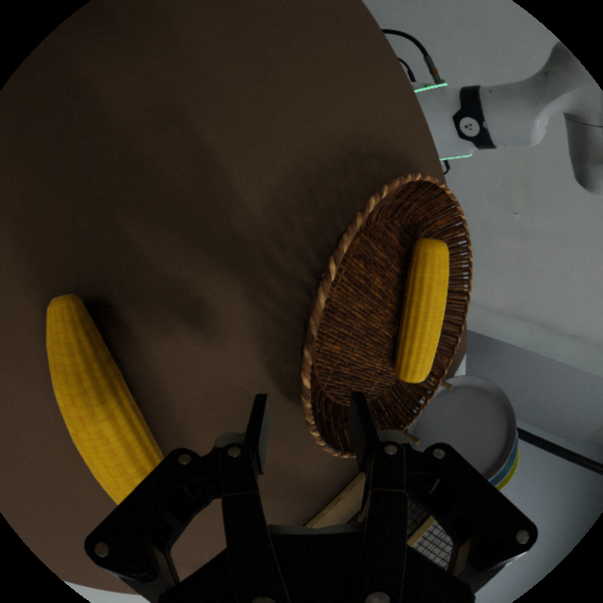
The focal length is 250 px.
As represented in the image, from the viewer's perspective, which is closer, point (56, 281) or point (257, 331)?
point (56, 281)

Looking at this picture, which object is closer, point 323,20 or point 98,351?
point 98,351

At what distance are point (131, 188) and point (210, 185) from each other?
0.046 metres

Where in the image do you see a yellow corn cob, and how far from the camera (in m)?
(101, 399), 0.084 m

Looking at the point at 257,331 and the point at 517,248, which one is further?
the point at 517,248

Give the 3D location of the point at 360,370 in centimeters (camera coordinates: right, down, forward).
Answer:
(5.8, 6.9, 24.1)

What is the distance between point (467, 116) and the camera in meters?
0.259

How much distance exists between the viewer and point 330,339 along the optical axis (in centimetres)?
20.4

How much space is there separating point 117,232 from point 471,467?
0.624 ft

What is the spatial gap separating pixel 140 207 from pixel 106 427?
0.112m

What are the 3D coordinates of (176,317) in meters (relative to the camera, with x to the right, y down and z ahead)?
(-0.074, 0.010, 0.137)

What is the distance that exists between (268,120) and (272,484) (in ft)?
1.086

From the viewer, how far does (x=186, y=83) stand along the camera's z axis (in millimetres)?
99

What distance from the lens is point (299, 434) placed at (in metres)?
0.225

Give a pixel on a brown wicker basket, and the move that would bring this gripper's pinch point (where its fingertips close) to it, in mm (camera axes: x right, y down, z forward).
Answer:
(358, 279), offset (43, -73, 81)

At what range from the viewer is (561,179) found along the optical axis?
0.648m

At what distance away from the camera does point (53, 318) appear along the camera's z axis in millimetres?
72

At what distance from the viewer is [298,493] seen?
0.257 m

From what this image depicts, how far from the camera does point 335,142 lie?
0.171 meters
